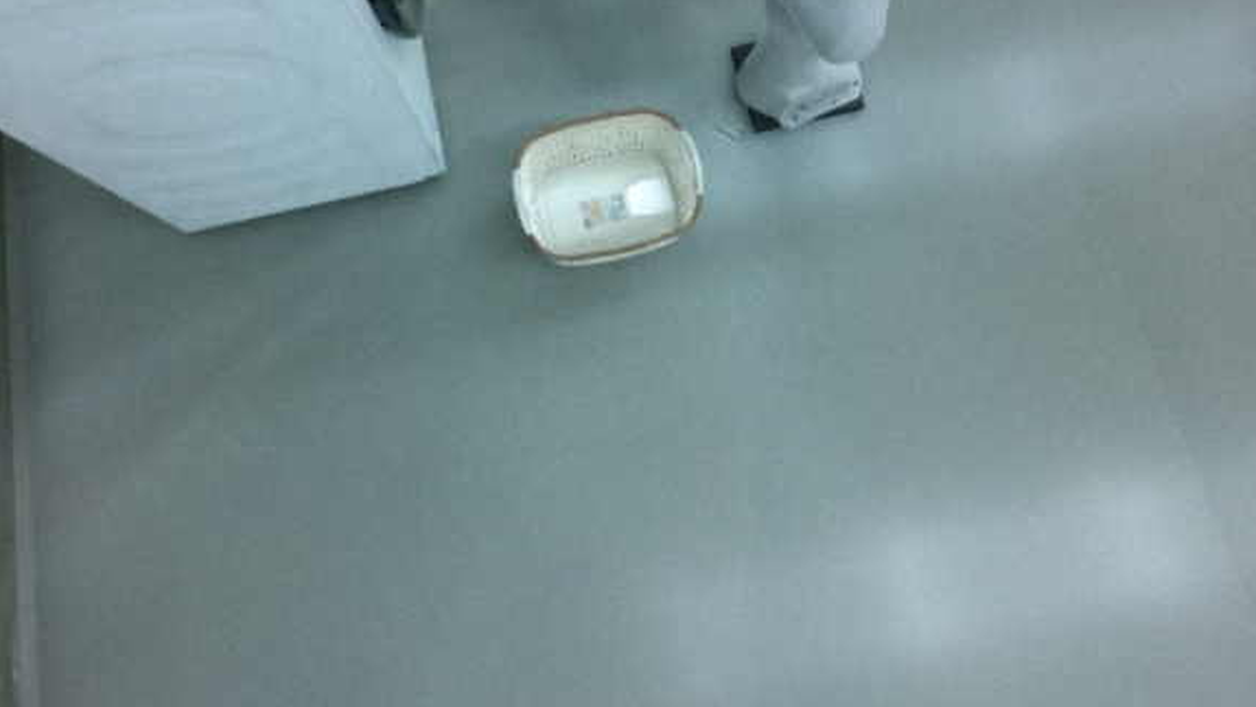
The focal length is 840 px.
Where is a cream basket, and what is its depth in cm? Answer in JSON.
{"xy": [600, 189], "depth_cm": 151.8}
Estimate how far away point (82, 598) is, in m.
1.369
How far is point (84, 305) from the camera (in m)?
1.496
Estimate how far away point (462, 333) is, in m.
1.464
